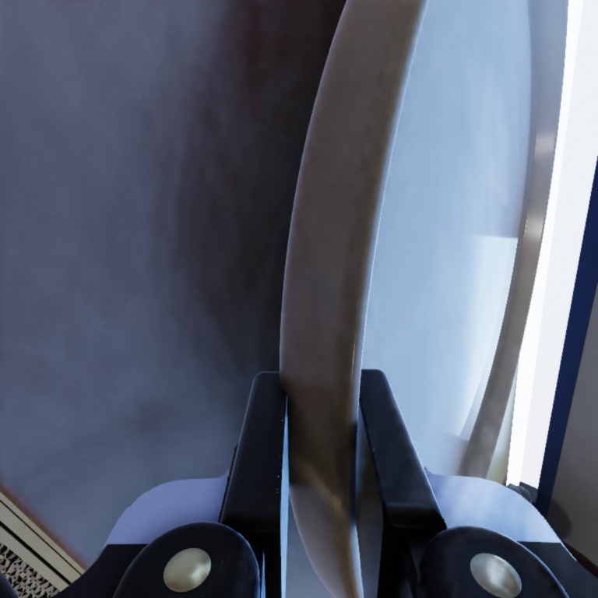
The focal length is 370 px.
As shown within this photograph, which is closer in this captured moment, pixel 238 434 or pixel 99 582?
pixel 99 582

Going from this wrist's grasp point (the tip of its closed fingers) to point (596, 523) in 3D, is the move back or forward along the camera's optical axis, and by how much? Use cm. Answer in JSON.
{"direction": "forward", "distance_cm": 40.0}

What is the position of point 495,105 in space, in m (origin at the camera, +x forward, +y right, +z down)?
(0.149, 0.079, -0.078)

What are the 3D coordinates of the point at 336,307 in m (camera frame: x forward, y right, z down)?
(0.054, 0.006, 0.001)

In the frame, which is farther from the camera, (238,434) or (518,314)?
(518,314)

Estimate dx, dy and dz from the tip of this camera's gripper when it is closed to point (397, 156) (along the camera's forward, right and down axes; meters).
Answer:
(0.007, 0.019, -0.057)

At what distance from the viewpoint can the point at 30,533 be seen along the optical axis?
216 millimetres

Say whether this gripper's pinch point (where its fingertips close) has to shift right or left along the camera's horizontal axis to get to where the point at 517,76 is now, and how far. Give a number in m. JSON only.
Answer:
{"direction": "right", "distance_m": 0.098}

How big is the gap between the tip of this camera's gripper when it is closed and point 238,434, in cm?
2.2

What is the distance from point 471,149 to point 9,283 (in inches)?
5.51

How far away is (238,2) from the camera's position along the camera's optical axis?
0.068 meters

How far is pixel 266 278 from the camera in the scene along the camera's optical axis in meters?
0.086

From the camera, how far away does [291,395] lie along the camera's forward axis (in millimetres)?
64

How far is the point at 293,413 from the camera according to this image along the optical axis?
6.5 cm

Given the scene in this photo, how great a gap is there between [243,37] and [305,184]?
0.112 ft

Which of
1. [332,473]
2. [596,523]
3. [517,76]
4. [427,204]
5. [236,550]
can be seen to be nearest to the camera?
[236,550]

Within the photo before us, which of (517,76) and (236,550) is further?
(517,76)

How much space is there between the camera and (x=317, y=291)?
5.7cm

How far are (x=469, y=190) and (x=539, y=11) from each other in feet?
0.347

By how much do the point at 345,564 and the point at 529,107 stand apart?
0.241 meters

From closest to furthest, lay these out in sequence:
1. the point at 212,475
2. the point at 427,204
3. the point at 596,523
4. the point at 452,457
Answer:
the point at 212,475 → the point at 427,204 → the point at 452,457 → the point at 596,523

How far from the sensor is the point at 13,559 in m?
0.214

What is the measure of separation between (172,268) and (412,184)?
0.064 m

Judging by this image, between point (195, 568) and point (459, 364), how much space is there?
16.7 centimetres

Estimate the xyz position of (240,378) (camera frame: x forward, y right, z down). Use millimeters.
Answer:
(85, -13, 18)

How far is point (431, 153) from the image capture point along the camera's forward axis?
102 millimetres

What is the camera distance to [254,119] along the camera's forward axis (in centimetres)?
7.5
